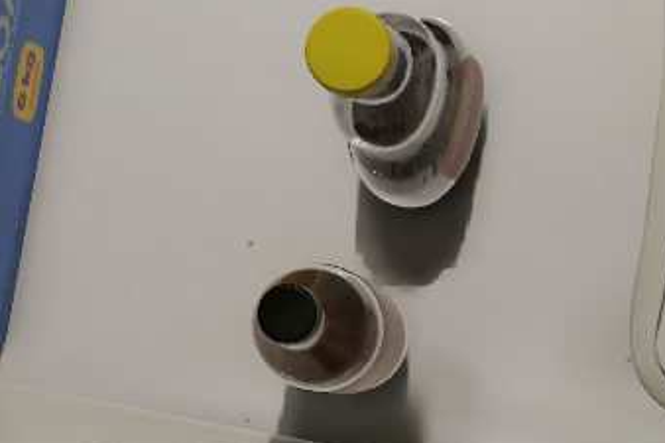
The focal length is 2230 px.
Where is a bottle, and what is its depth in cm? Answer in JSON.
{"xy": [427, 115], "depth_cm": 108.8}
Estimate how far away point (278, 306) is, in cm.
103.9
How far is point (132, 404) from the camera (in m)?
1.233
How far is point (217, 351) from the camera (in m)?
1.233
